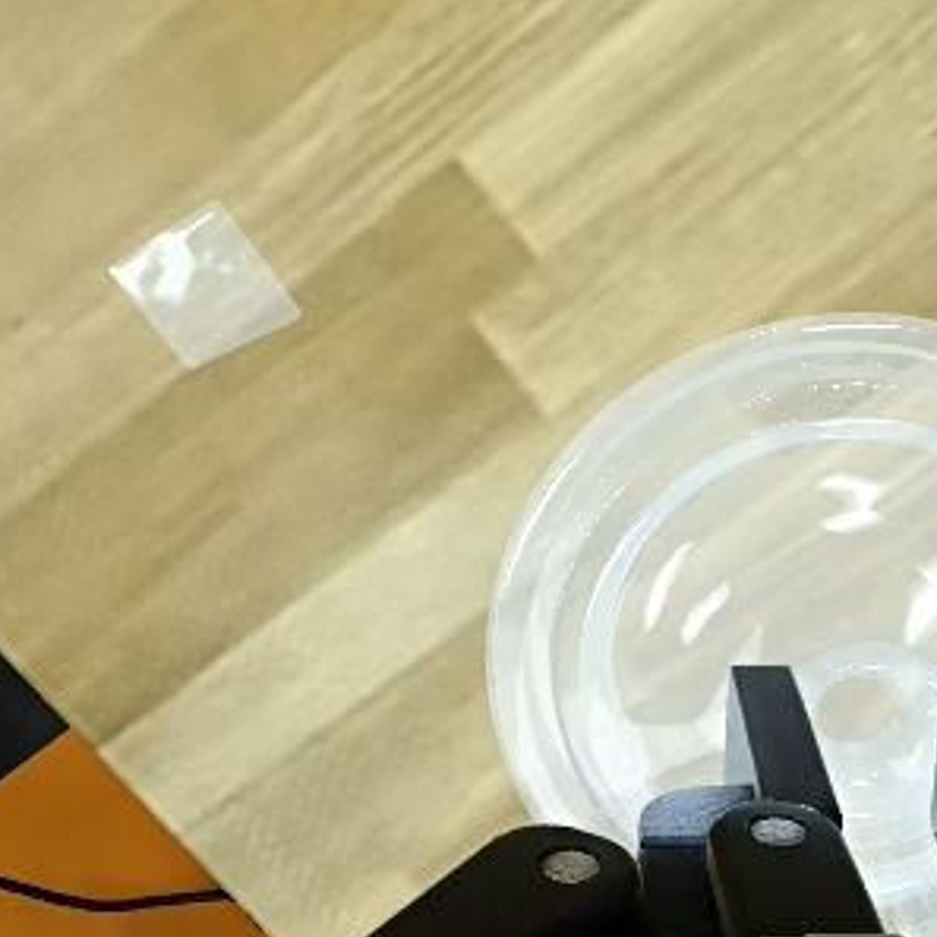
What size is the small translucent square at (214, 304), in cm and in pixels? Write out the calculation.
Real span ~ 2.7 cm
Edge pixels: (162, 233), (244, 343)
Apparent span = sqrt((244 - 162)**2 + (343 - 233)**2) = 137 px
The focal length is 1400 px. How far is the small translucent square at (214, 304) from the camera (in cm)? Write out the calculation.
Distance = focal length * real span / apparent span = 1400 * 2.7 / 137 = 27.6 cm
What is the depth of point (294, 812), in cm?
32.7
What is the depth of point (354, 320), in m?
0.29
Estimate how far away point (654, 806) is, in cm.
13.7
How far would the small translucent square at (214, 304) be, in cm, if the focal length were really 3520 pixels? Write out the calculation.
Distance = focal length * real span / apparent span = 3520 * 2.7 / 137 = 69.4 cm
